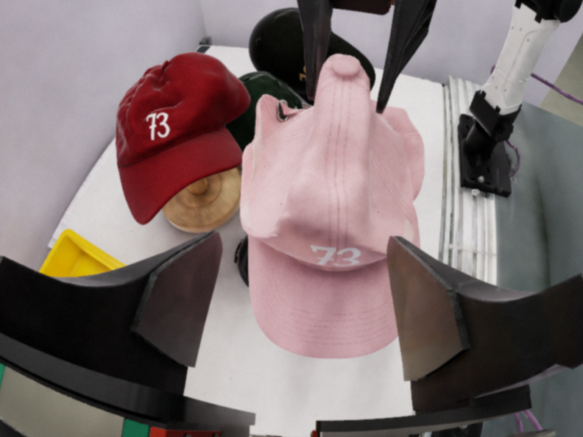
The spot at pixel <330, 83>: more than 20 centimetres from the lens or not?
no
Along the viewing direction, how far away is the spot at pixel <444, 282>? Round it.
The range from the camera to the spot at pixel <444, 282> is 8 centimetres.
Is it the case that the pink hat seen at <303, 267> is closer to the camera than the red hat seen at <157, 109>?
yes
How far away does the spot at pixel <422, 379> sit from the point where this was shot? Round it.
The z-distance from the camera to the spot at pixel <422, 379> is 10 centimetres.
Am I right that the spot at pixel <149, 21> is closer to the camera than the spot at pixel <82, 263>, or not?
no
